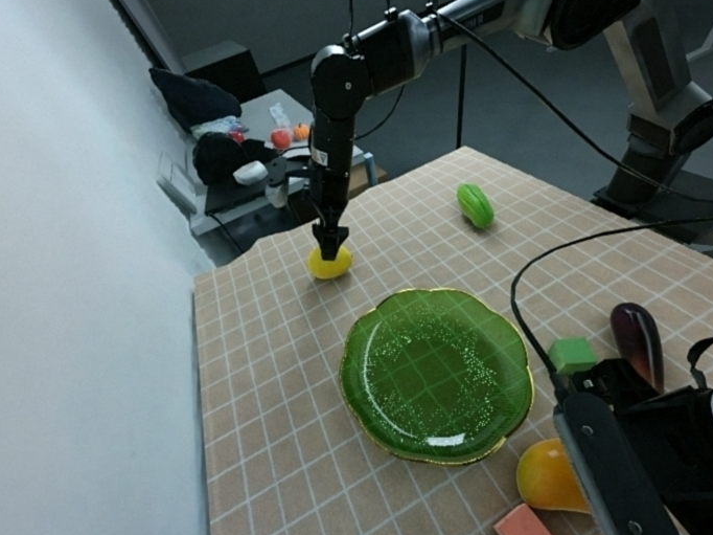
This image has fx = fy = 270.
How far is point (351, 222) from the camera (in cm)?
64.6
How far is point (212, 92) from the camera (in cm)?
133.9
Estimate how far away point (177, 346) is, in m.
0.490
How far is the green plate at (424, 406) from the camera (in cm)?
33.9
